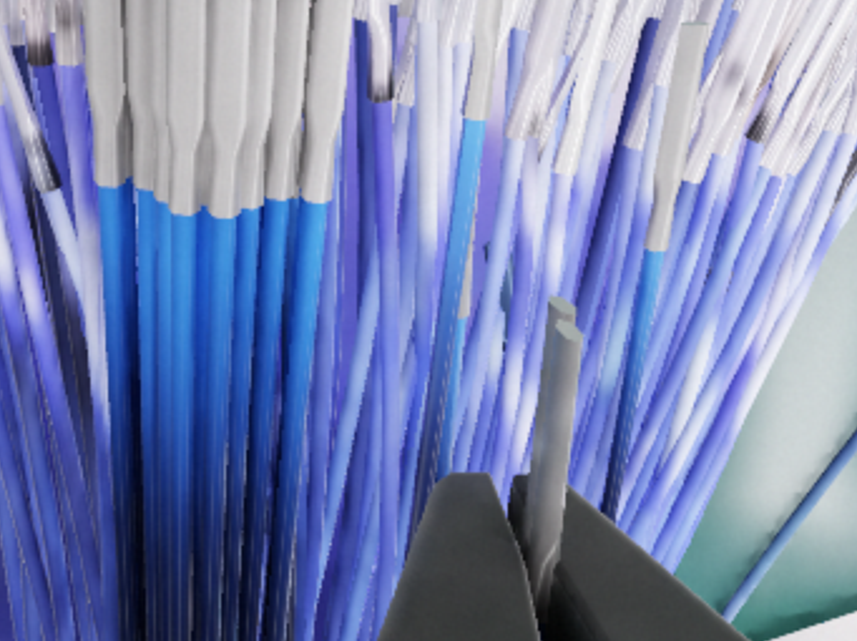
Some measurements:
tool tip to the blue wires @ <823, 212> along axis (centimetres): 4.2
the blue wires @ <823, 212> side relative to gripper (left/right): right
